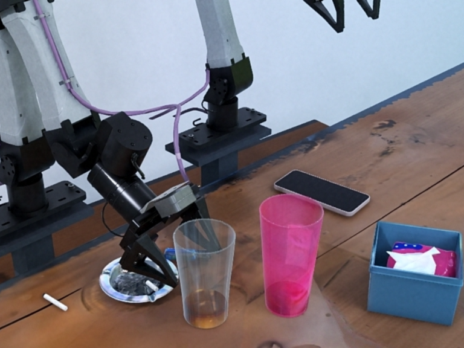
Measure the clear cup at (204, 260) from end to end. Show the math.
Actual size ~ 15.2 cm
Opposite edges: (204, 218), (204, 328)
Apparent size = 328 - 218 = 110 px
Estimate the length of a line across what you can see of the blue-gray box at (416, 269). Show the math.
Actual size ~ 13.9 cm
Opposite edges: (409, 318), (423, 227)
Apparent size = sqrt((423 - 409)**2 + (318 - 227)**2) = 92 px
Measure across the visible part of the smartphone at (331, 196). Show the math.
Actual size ~ 16.4 cm
Opposite edges: (281, 178), (362, 207)
Apparent size = sqrt((362 - 281)**2 + (207 - 178)**2) = 86 px
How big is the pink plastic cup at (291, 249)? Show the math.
Actual size ~ 17.4 cm
Opposite edges: (291, 194), (291, 317)
Apparent size = 317 - 194 = 123 px
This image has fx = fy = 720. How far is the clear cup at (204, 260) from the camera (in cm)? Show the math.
Distance = focal length * actual size / apparent size = 720 * 15.2 / 110 = 99.5 cm
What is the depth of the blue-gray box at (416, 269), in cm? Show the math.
Distance = focal length * actual size / apparent size = 720 * 13.9 / 92 = 108.8 cm
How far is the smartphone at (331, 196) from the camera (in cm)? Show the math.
Distance = focal length * actual size / apparent size = 720 * 16.4 / 86 = 137.3 cm
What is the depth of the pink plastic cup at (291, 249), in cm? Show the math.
Distance = focal length * actual size / apparent size = 720 * 17.4 / 123 = 101.9 cm
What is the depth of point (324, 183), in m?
1.326
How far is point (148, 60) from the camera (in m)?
1.946
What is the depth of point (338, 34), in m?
2.464
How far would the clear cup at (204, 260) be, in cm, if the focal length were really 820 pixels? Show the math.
Distance = focal length * actual size / apparent size = 820 * 15.2 / 110 = 113.3 cm
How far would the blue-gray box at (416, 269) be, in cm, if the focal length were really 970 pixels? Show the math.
Distance = focal length * actual size / apparent size = 970 * 13.9 / 92 = 146.6 cm
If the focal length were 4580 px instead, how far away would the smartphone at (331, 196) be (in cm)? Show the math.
Distance = focal length * actual size / apparent size = 4580 * 16.4 / 86 = 873.4 cm
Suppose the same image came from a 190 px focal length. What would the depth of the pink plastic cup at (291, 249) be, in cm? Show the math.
Distance = focal length * actual size / apparent size = 190 * 17.4 / 123 = 26.9 cm
